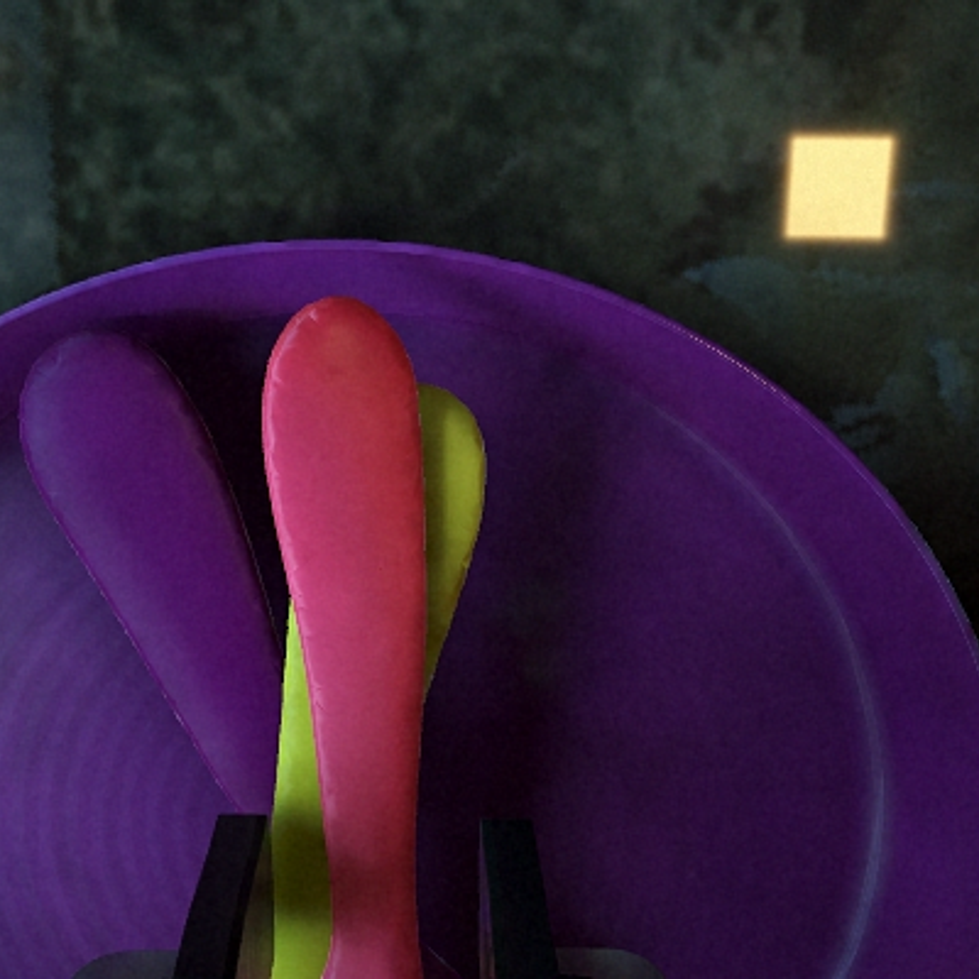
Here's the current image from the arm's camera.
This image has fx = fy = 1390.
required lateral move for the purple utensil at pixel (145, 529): left
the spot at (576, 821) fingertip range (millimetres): 39
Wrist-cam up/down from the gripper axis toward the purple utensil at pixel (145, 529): up
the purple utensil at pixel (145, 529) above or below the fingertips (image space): above
